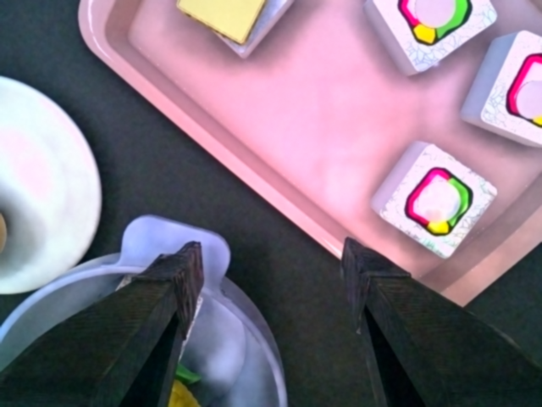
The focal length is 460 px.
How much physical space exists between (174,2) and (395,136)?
0.115 m

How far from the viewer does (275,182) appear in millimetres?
206

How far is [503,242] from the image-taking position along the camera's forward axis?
0.686 feet

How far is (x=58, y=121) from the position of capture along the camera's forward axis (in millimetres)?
198

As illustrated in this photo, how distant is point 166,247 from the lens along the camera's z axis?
0.536ft

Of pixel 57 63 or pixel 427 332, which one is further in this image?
pixel 57 63

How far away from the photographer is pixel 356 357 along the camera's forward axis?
234 mm

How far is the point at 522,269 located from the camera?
0.738 feet

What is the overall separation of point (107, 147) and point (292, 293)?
11.3 centimetres

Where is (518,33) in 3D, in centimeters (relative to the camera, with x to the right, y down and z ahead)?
(9.7, -6.7, 17.9)

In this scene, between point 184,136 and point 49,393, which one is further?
point 184,136

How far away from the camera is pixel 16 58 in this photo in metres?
0.203

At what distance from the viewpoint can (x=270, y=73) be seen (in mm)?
203

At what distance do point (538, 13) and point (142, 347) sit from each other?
209 mm

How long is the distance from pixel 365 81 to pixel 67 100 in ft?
0.443

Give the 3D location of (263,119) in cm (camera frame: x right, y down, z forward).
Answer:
(-0.3, -3.8, 20.8)

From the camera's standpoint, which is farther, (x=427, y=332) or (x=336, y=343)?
(x=336, y=343)
